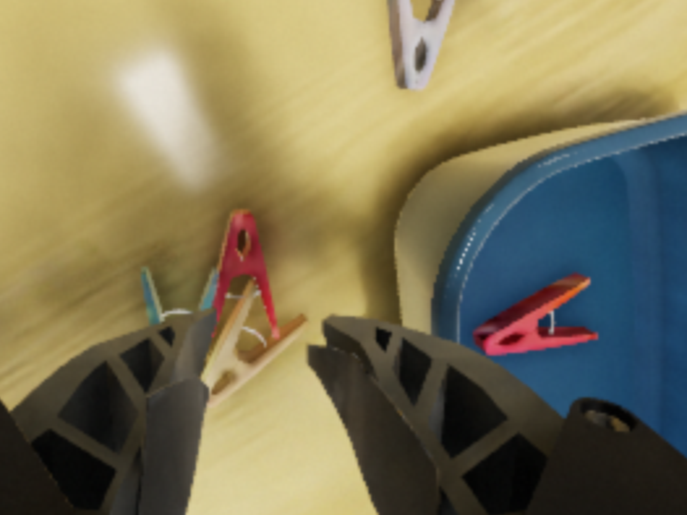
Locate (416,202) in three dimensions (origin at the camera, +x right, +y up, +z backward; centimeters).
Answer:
(2.4, 2.4, -18.2)

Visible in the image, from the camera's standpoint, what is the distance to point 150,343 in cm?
9.2

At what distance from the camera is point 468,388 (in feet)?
0.279

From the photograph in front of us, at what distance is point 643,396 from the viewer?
27.6cm

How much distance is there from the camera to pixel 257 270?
0.581 feet

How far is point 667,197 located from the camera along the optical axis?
0.228m

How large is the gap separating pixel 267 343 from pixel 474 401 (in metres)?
0.124

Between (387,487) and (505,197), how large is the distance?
0.258 ft

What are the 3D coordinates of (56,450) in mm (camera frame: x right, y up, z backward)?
(-42, -27, -61)

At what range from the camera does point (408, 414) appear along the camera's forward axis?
0.243ft

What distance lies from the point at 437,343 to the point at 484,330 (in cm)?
13.4

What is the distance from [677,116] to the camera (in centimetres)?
13.6

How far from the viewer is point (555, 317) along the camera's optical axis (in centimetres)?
24.3

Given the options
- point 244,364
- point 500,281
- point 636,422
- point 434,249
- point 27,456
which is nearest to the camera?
point 27,456

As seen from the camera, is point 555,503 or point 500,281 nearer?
point 555,503

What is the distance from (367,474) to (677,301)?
0.708ft

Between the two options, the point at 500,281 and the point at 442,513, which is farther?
the point at 500,281
